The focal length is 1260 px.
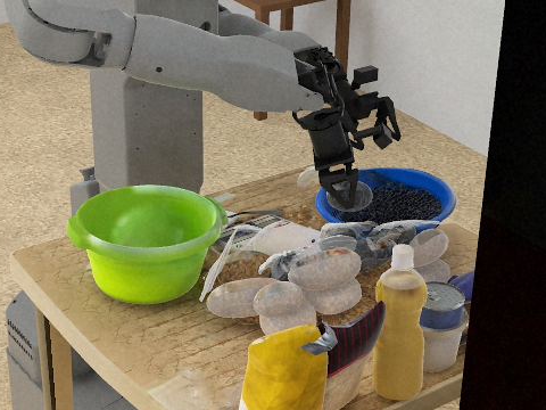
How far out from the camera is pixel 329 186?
2.12 m

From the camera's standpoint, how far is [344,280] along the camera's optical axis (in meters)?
2.10

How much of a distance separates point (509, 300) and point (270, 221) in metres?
0.85

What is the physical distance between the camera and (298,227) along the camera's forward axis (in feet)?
7.87

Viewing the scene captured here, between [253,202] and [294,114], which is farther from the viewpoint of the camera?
[253,202]

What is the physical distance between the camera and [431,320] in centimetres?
197.5

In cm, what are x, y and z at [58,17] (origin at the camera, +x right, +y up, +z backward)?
(-32.6, 28.5, -190.8)

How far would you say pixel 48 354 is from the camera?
2.41 m

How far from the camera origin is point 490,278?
1.69 m

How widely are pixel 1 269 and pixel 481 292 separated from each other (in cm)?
233.7

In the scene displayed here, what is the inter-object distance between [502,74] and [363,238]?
2.210 ft

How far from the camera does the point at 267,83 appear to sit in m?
2.02

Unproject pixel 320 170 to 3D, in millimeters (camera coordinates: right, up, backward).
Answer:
(80, 59, -2126)

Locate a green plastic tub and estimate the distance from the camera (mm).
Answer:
(148, 263), 2146 mm

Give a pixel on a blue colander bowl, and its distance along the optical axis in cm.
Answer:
(416, 178), 245.9 cm

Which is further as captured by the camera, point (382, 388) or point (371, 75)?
point (371, 75)

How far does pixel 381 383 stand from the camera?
76.62 inches

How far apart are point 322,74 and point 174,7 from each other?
439 millimetres

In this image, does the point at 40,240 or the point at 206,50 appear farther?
the point at 40,240
